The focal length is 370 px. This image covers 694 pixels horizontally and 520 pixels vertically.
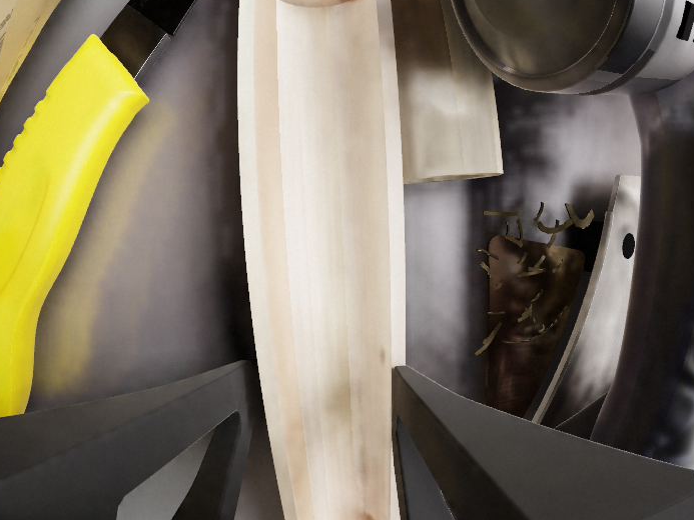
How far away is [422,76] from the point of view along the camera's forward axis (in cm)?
7.4

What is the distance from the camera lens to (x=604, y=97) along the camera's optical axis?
4.66 inches

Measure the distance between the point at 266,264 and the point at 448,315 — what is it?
6.2cm

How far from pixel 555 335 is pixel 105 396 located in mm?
161

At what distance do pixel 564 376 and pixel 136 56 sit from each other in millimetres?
167

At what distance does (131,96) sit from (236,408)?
79mm

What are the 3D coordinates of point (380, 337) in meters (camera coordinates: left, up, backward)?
(-0.008, -0.019, -0.089)

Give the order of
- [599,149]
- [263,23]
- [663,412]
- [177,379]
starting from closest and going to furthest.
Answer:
1. [663,412]
2. [263,23]
3. [177,379]
4. [599,149]

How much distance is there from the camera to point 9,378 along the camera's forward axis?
0.07 meters

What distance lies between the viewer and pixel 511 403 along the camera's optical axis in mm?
122

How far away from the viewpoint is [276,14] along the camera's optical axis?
8.2 cm

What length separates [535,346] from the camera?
0.395 feet

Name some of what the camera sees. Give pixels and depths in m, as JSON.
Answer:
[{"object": "yellow utility knife", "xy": [92, 105], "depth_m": 0.068}]

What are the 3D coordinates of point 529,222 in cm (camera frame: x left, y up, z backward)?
(-6.3, 1.3, -11.6)

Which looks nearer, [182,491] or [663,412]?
[663,412]

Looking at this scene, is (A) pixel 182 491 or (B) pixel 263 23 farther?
(A) pixel 182 491

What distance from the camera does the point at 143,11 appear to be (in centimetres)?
7.5

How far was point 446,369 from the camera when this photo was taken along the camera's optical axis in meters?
0.12
